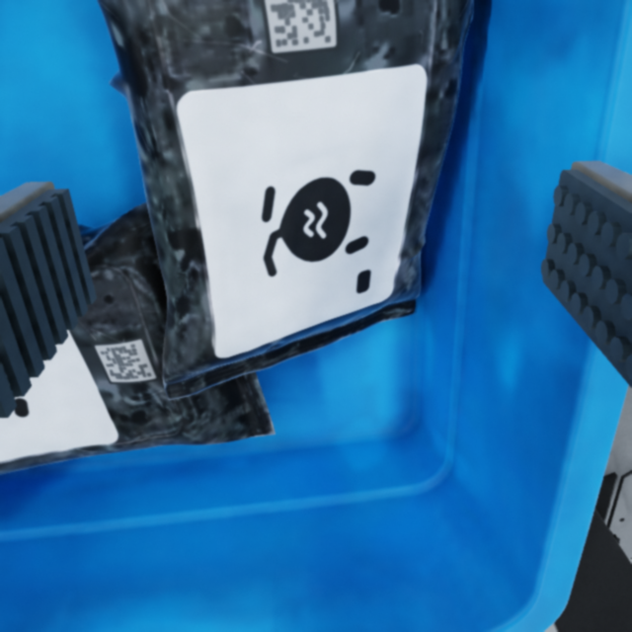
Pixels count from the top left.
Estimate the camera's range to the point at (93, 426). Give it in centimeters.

17.0 cm

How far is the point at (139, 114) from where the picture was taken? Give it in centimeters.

10.8 cm

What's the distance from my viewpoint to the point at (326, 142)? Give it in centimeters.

12.1 cm

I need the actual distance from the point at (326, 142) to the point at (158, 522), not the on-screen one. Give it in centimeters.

14.9 cm

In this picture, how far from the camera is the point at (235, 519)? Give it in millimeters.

199 mm

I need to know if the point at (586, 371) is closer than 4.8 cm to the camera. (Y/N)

N

